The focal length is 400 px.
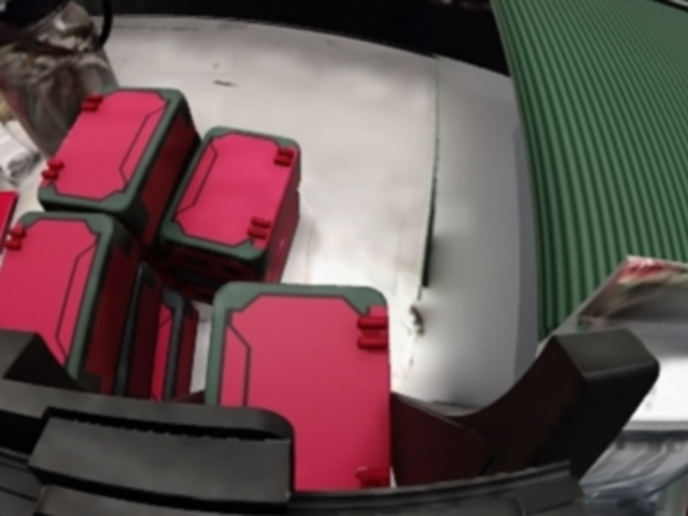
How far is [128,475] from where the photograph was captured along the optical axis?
1.27 inches

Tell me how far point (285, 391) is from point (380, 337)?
1.61 inches

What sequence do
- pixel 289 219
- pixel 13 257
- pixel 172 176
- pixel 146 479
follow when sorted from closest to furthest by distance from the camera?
1. pixel 146 479
2. pixel 13 257
3. pixel 172 176
4. pixel 289 219

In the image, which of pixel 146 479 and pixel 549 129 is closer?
pixel 146 479

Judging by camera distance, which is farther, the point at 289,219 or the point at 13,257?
the point at 289,219

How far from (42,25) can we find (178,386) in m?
0.274

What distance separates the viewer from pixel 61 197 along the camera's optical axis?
0.189 meters

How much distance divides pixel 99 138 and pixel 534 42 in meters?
0.288

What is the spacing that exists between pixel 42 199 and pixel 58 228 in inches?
1.11

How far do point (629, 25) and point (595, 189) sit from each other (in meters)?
0.192

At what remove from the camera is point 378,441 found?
0.453ft

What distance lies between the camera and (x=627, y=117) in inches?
7.21

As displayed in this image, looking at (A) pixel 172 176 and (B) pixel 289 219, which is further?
(B) pixel 289 219

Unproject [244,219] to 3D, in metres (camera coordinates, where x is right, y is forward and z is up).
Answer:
(-0.062, 0.246, 0.024)

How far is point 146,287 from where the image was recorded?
230mm

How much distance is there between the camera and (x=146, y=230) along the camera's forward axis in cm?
21.7

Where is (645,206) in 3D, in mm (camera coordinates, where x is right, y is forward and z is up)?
(147, 157, 24)

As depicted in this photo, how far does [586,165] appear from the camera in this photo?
0.172m

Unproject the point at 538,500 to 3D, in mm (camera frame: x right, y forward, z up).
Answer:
(24, 38, -28)

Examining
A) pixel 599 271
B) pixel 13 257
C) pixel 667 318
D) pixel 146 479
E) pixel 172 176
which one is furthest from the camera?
pixel 172 176

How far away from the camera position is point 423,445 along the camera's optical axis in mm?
107

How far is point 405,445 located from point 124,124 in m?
0.234

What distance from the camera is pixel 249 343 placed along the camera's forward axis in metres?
0.149
